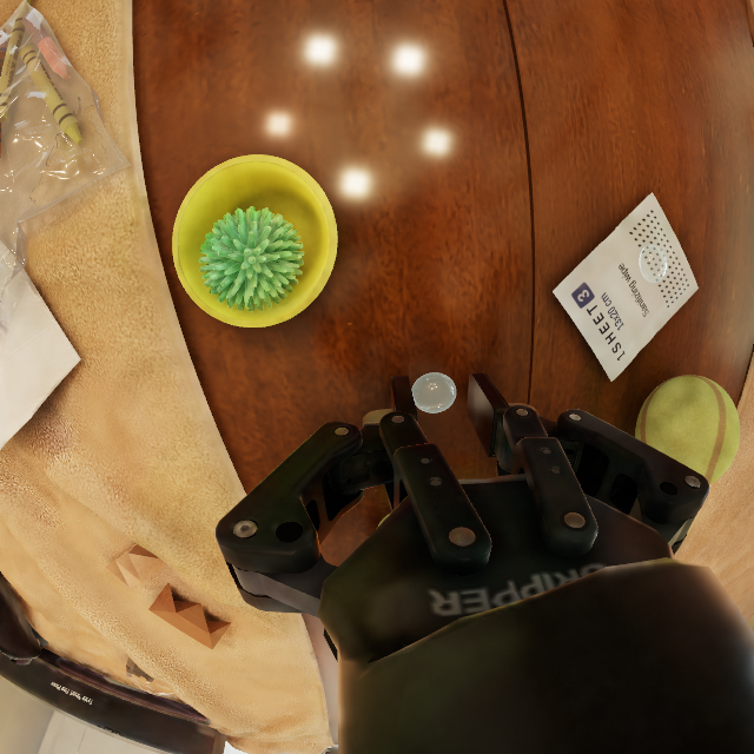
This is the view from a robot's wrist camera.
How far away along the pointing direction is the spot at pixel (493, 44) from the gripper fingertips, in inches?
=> About 0.4 in along the axis.
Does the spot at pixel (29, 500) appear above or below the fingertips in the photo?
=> The spot at pixel (29, 500) appears below the fingertips in the photo.
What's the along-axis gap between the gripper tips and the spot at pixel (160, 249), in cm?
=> Something like 0.8 cm.
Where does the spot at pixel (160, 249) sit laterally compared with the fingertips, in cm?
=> Estimate: 12.5 cm left.
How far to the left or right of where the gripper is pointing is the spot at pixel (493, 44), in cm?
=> 2.4 cm right to line up with the spot at pixel (493, 44).
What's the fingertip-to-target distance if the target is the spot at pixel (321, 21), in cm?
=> 17.6 cm away.
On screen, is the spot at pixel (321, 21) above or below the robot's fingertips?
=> In the photo, the spot at pixel (321, 21) is above the robot's fingertips.
